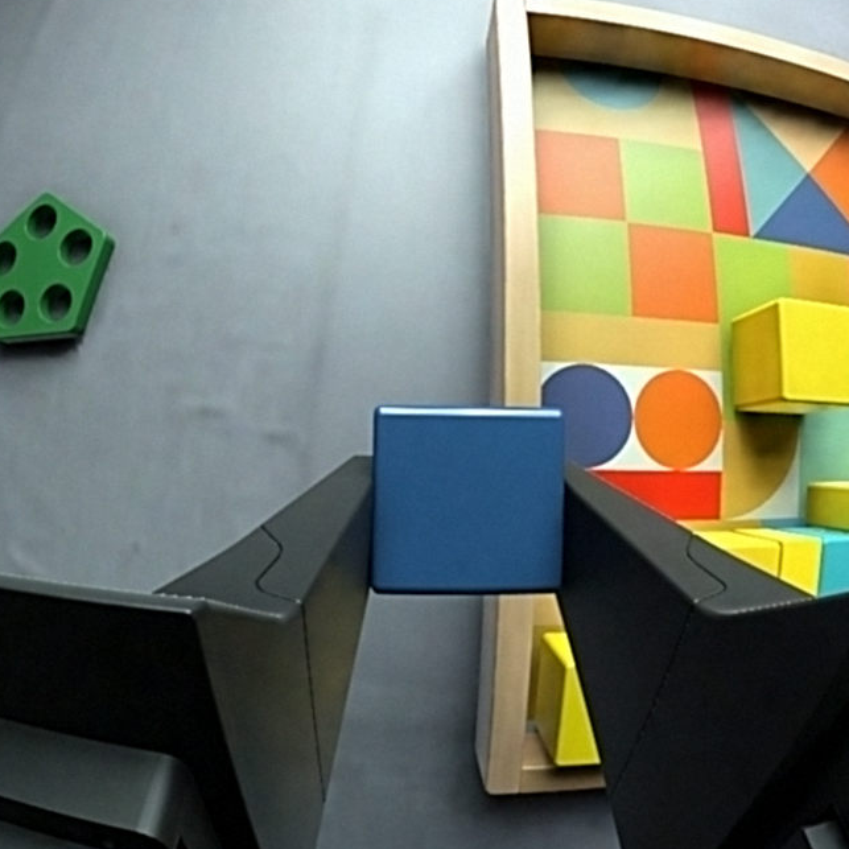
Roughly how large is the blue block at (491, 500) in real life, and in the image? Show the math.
Actual size ≈ 2.9 cm
Edges: (372, 499), (563, 502)
Size in pixels = √((563 − 372)² + (502 − 499)²) = 191 px
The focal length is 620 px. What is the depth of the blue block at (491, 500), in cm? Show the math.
Distance = focal length × actual size ÷ size in pixels = 620 × 2.9 ÷ 191 = 9.4 cm
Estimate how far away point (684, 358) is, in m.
0.17
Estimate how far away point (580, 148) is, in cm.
17.8
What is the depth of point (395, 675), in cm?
17.6
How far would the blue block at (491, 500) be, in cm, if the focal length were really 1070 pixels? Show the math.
Distance = focal length × actual size ÷ size in pixels = 1070 × 2.9 ÷ 191 = 16.2 cm
